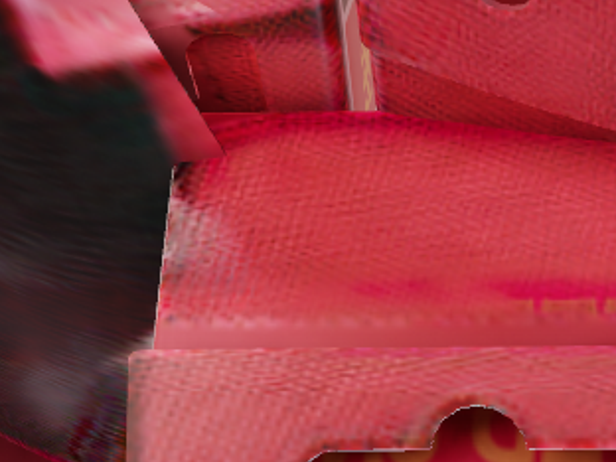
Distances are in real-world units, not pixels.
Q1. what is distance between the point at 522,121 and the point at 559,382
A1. approx. 1.3 inches

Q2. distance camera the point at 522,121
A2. approx. 5.2 inches

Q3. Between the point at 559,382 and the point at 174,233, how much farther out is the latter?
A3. approx. 0.8 inches

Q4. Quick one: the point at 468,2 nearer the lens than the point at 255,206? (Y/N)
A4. Y

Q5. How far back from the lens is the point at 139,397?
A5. approx. 4.5 inches

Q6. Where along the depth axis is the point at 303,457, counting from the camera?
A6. approx. 4.4 inches

